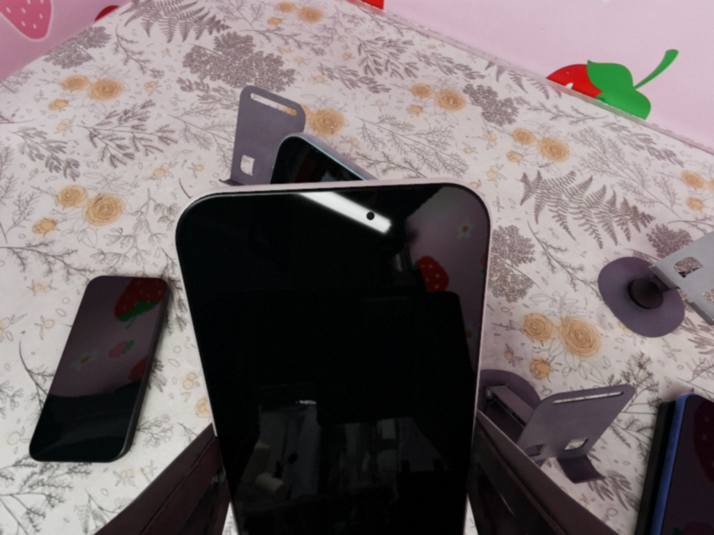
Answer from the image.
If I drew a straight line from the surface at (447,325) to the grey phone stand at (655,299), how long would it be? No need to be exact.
That's roughly 0.36 metres.
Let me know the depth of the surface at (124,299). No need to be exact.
Roughly 0.27 metres from the viewpoint.
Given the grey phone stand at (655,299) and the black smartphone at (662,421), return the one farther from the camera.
Probably the grey phone stand.
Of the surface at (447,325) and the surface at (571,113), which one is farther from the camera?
The more distant is the surface at (571,113).
